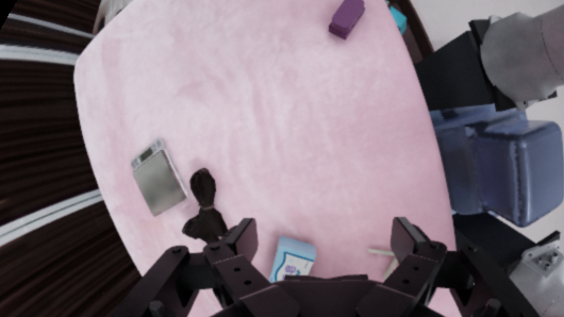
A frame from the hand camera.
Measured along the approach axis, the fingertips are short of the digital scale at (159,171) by 21 centimetres.
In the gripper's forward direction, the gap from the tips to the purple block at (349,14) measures 19 centimetres.
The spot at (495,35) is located 42 centimetres from the end effector's fingertips.
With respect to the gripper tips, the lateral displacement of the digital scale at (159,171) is 29 centimetres to the left.
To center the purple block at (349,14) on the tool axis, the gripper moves 4 centimetres to the right and 23 centimetres up.
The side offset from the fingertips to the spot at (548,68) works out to 31 centimetres to the right.
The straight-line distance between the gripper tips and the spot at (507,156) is 45 centimetres.
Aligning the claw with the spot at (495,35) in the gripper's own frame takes 29 centimetres to the right and 24 centimetres up.
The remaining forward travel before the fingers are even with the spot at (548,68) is 8 centimetres.
